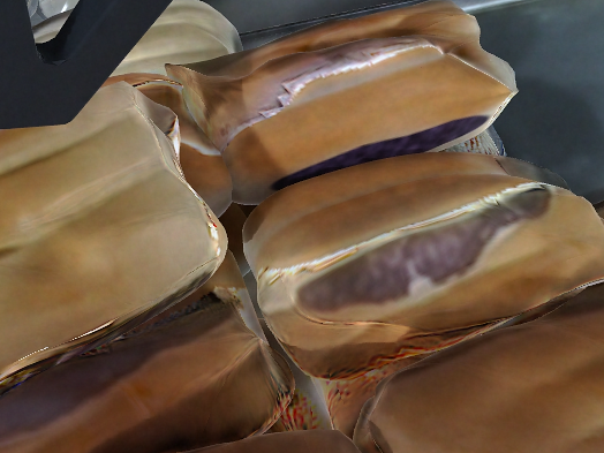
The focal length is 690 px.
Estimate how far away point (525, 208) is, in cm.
20.5
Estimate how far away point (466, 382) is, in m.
0.162
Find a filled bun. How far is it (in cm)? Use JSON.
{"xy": [360, 293], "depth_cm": 18.3}
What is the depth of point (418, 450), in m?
0.155
